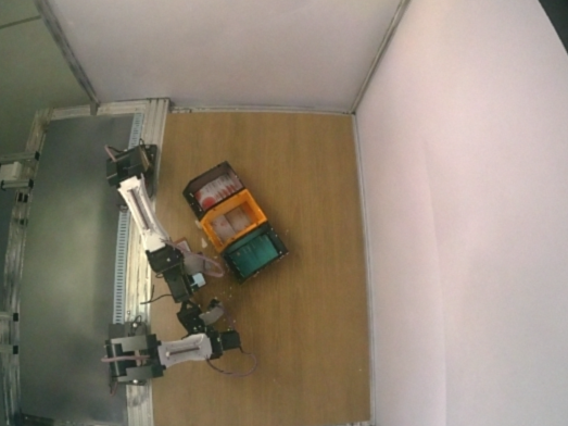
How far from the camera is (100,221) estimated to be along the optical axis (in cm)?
114.1

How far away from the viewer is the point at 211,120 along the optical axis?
1294 millimetres

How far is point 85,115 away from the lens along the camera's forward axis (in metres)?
1.26

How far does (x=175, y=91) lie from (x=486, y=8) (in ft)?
3.57

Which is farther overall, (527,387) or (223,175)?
(223,175)

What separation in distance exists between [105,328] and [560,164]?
1.23m

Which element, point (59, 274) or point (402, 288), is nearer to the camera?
point (402, 288)

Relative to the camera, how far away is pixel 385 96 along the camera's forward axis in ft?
3.47

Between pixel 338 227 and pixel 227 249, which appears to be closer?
pixel 227 249

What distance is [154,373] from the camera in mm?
634

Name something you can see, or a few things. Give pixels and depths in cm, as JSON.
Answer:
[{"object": "green credit cards", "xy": [256, 246], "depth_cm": 115.5}, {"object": "yellow bin", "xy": [242, 196], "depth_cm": 114.6}]

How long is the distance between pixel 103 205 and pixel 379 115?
97.8 centimetres

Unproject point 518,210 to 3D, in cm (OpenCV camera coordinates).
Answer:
(36.3, -1.0, 48.0)

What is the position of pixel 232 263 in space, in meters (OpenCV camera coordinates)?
(-0.158, 0.155, 1.099)

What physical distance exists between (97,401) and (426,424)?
3.250 feet

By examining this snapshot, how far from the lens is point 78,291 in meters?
1.06

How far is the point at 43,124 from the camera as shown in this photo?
1.23m

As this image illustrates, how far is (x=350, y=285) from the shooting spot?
3.795 ft
